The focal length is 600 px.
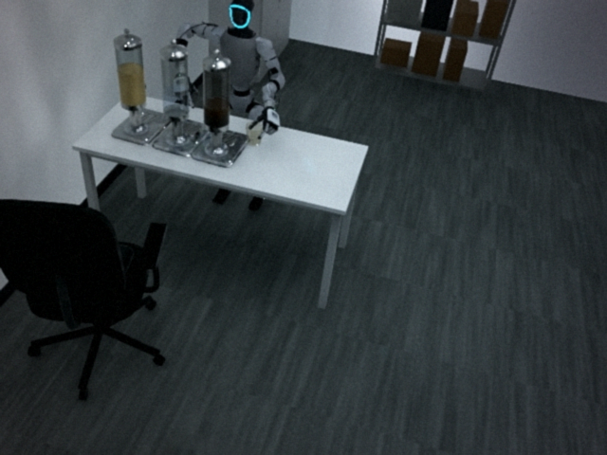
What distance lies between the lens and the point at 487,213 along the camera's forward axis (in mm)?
4074

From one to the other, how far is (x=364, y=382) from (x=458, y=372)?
495mm

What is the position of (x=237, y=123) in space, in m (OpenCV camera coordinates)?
(-0.361, -0.568, 3.304)

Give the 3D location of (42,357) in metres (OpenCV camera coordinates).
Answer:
(-1.244, 0.621, 2.873)

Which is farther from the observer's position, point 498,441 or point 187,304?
point 187,304

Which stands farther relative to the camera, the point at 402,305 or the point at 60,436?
the point at 402,305

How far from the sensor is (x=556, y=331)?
3.316 m

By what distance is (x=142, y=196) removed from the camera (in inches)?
151.32

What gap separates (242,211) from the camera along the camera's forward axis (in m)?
3.845

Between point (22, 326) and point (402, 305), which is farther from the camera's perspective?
point (402, 305)

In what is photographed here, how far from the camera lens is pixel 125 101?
9.700 feet

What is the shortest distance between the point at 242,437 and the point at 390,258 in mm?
1464

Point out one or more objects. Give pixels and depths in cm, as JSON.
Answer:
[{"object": "drink dispenser", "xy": [173, 87], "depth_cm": 282.3}, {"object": "office chair", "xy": [61, 243], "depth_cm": 215.8}, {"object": "translucent cup", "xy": [252, 138], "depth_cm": 304.4}]

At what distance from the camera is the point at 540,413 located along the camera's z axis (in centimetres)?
289.8

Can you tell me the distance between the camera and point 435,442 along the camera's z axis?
8.956 ft

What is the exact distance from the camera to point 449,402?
9.510ft

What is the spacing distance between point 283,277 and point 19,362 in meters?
1.403

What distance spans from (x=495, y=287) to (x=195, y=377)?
1.803m
